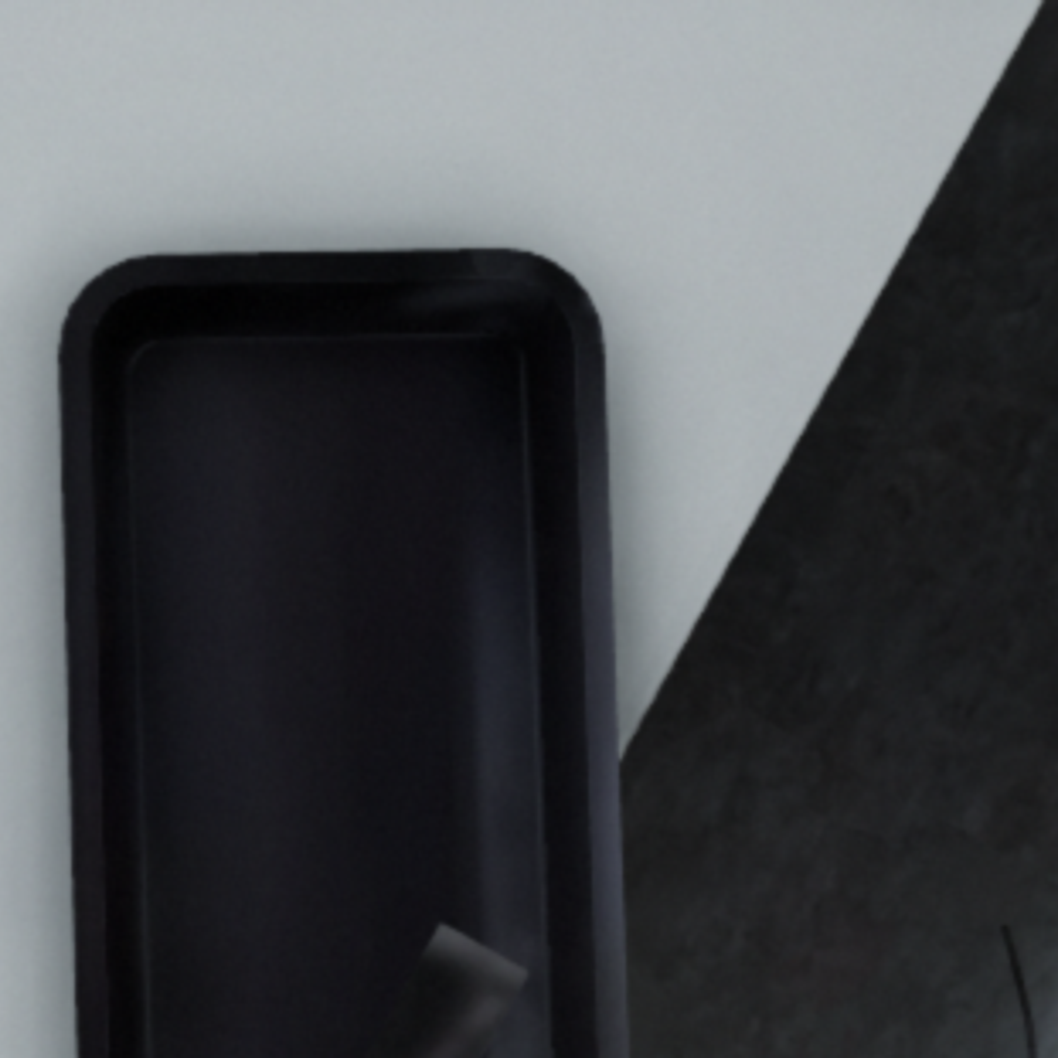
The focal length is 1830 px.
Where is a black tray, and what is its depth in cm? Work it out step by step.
Location: (318, 603)
Endpoints: (71, 800), (619, 786)
Apparent size = √((619 − 71)² + (800 − 786)²) = 548 px
True size ≈ 12.0 cm
Depth = focal length × true size / apparent size = 1830 × 12.0 / 548 = 40.1 cm
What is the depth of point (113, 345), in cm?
41.1
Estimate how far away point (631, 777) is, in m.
1.218
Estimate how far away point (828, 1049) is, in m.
1.220
